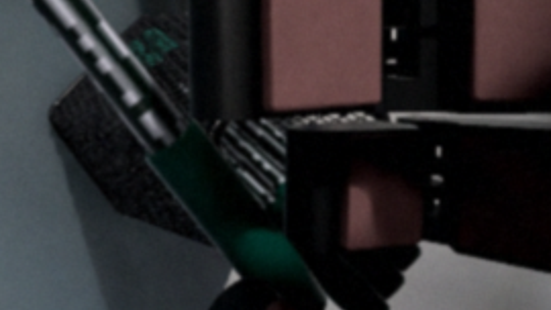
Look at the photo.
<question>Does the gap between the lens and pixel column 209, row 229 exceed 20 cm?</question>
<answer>no</answer>
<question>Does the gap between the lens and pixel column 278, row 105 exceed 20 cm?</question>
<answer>no</answer>
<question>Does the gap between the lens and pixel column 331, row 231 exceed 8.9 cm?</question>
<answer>yes</answer>
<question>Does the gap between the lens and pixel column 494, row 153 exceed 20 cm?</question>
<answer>no</answer>
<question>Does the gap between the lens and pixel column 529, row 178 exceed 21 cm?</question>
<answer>no</answer>
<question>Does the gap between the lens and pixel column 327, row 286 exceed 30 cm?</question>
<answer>no</answer>
